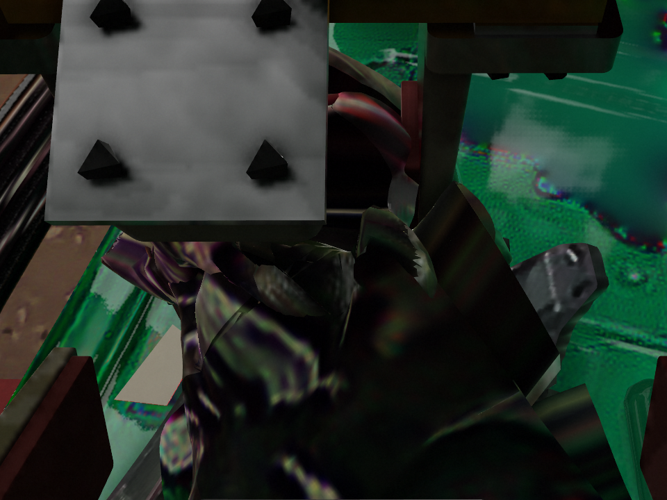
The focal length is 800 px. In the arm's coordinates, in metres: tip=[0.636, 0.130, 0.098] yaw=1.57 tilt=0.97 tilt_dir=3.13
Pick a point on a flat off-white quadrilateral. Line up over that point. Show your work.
Flat off-white quadrilateral: pixel (167, 357)
Spot straight below the gripper: (377, 438)
Offset right in the image ≈ -0.090 m
Offset up in the image ≈ 0.083 m
Image right, in the arm's axes = (cos(yaw), sin(yaw)) = (cos(1.57), sin(1.57)) = (0.001, 1.000)
Image up, in the arm's axes = (-sin(yaw), cos(yaw)) = (-1.000, 0.001)
Move = offset right × image right + offset up × image up = -0.090 × (0.001, 1.000) + 0.083 × (-1.000, 0.001) = (-0.083, -0.090) m
Goal = tip + move = (0.636, 0.130) + (-0.083, -0.090) = (0.553, 0.040) m
Length of the move = √((-0.083)² + (-0.090)²) = 0.122 m
Already lined up (within 0.02 m)? 0.122 ≥ 0.02, so no
